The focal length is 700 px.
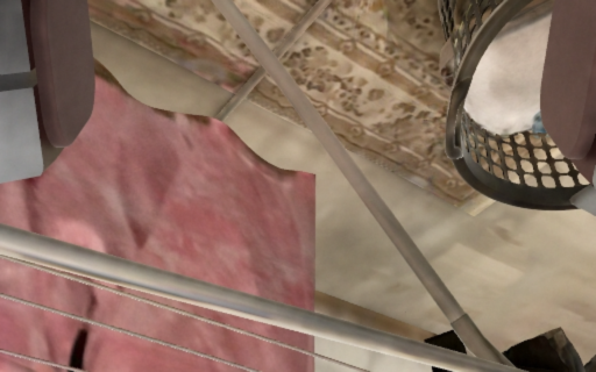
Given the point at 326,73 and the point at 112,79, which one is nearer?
the point at 112,79

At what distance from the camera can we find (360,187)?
617 millimetres

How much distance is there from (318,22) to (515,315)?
1.162m

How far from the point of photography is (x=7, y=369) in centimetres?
53.2

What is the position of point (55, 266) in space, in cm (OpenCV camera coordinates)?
(-11.9, 4.0, 34.5)

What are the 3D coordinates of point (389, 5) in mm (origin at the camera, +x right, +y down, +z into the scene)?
(151, -299, 1156)

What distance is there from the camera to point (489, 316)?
6.384ft

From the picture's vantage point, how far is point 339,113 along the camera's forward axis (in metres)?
1.322

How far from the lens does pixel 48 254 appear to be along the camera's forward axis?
0.340 meters

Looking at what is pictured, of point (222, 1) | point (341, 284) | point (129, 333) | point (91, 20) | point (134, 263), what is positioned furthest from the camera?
point (341, 284)

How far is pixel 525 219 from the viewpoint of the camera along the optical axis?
1632mm

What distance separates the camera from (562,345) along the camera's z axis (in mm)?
756

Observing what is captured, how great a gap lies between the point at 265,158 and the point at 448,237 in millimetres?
522

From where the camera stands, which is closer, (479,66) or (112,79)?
(112,79)

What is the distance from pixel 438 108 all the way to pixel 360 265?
514 mm

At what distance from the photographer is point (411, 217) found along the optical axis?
1.587 m

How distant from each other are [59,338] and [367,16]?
78.1cm
